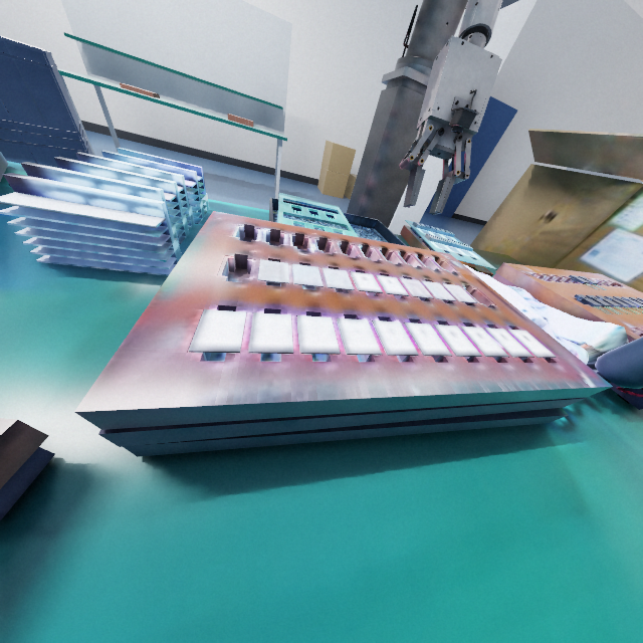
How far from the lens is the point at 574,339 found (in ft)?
0.699

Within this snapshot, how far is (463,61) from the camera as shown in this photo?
298 millimetres

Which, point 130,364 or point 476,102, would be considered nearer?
point 130,364

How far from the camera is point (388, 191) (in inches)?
26.37

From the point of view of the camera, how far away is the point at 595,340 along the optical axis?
0.208 metres

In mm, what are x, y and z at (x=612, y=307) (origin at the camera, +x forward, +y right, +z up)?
(254, 370, 17)

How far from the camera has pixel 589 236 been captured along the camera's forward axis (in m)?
0.476

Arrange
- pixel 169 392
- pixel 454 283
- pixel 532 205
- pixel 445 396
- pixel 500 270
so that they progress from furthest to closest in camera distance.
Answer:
pixel 532 205
pixel 500 270
pixel 454 283
pixel 445 396
pixel 169 392

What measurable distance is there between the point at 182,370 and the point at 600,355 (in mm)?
352

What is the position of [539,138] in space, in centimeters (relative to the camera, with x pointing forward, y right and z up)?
(51.2, 55.7, 46.9)

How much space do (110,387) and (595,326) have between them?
38.7 cm

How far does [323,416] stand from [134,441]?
0.253 feet

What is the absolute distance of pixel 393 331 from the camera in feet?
0.403

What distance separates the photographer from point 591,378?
0.444ft

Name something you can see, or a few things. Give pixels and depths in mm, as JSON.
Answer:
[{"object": "brown pad tray", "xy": [179, 386], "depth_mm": 73}, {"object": "heat sink", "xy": [89, 222], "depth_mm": 155}, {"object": "green board", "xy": [305, 210], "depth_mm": 322}]

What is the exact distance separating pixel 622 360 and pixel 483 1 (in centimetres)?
49.5

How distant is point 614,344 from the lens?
0.197 m

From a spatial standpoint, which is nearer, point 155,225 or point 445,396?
point 445,396
